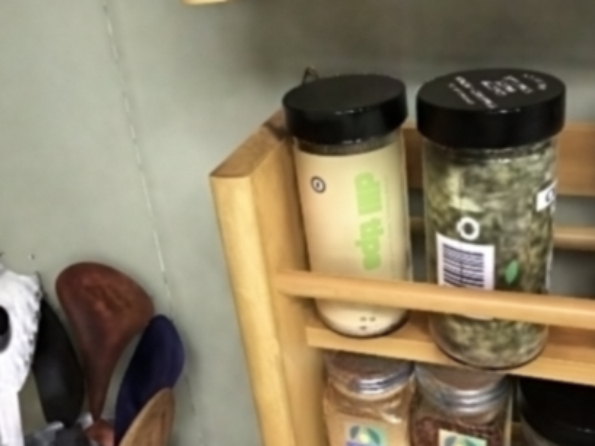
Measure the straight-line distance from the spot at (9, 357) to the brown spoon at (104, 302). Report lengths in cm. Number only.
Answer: 8.4
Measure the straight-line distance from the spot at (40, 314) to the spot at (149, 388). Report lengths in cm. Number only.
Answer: 9.9
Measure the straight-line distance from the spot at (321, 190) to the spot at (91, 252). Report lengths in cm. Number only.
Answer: 22.6
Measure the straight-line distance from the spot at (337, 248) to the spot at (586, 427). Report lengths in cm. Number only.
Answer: 11.8
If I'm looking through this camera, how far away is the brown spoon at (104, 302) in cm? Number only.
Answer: 39.8
